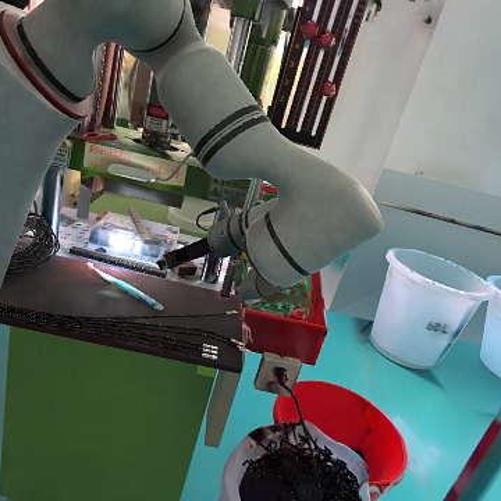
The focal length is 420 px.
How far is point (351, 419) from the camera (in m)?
1.498
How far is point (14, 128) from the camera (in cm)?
35.6
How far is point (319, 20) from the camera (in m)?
0.761
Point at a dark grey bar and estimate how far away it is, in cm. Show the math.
Location: (80, 251)
Endpoints: (69, 249), (166, 275)
Size in pixels = sqrt((166 - 69)**2 + (275 - 249)**2) = 100 px
Physical size ~ 21.6 cm
Distance from the camera = focal length * physical size / size in pixels = 420 * 21.6 / 100 = 90.7 cm
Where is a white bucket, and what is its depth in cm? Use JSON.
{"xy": [436, 301], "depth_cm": 226.7}
